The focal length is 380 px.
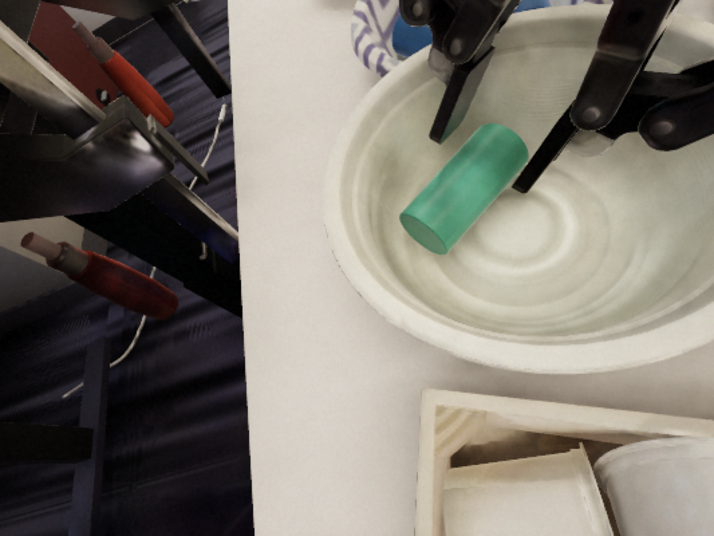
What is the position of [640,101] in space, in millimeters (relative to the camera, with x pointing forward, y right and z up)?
(120, 84, 50)

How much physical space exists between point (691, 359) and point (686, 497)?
0.084 meters

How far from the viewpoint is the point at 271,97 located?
0.300 meters

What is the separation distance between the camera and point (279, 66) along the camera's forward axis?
0.315 m

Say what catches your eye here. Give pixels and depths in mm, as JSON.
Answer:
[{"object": "green block", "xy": [460, 177], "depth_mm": 174}]

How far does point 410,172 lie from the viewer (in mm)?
202

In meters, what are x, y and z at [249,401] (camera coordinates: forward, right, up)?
(0.196, -0.057, -0.070)

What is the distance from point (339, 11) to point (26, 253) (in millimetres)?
1327

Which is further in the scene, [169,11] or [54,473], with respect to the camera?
[54,473]

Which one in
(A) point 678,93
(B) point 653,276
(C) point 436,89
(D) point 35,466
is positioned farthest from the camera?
(D) point 35,466

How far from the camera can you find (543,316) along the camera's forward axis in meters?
0.167

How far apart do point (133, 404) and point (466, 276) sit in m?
1.251

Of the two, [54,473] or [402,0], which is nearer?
[402,0]

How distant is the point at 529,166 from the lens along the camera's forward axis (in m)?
0.154

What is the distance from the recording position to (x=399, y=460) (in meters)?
0.165

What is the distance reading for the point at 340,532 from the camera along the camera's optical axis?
0.524 ft

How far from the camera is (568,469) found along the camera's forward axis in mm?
115

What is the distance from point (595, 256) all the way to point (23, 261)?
4.992 feet
